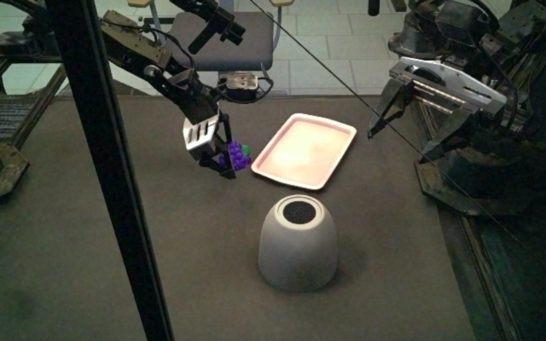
Query: Judging by depth only, is the grey rounded container at [312, 233] nearer to the viewer than the pale pink rectangular tray at [304, 159]?
Result: Yes.
Query: I'd like the distance from the camera to pixel [275, 286].
Result: 76.6 cm.
Query: What's the depth of pixel [359, 205] in this frame?
Result: 90.0 cm.
